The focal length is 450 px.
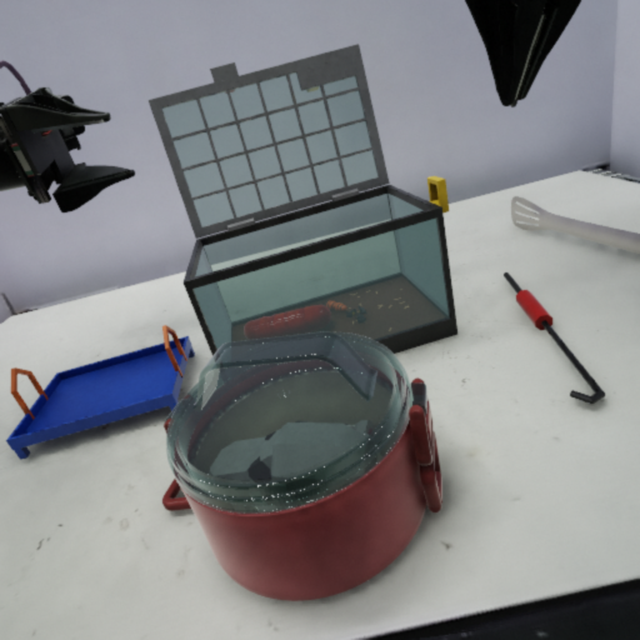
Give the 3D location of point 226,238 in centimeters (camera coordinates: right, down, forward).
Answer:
(-10.2, -9.0, 50.0)

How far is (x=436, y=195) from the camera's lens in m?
0.406

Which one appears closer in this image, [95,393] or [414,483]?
[414,483]

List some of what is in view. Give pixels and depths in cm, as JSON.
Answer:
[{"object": "tank", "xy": [338, 244], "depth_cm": 38.0}, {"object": "blue tray", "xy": [86, 409], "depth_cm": 44.8}, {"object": "red hook", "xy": [538, 313], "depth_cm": 40.9}, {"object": "red round container", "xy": [354, 549], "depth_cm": 22.8}, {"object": "round lid", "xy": [270, 433], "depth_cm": 23.7}]

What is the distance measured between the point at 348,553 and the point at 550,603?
3.81 inches

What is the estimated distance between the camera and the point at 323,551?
0.223 meters

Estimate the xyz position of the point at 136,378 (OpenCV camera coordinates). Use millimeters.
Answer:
(-194, 62, 482)

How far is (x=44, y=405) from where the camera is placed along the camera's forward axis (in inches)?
18.78

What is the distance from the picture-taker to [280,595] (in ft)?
0.784

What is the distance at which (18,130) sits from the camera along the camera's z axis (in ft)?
1.326

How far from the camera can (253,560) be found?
0.758 feet

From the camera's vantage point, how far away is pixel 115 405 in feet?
1.446

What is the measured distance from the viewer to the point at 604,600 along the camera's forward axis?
20.9 centimetres

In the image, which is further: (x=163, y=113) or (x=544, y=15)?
(x=163, y=113)

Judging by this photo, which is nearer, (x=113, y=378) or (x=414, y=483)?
(x=414, y=483)

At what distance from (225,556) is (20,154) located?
0.396 m

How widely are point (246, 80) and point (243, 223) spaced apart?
14.3 cm

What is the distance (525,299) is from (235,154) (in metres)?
0.330
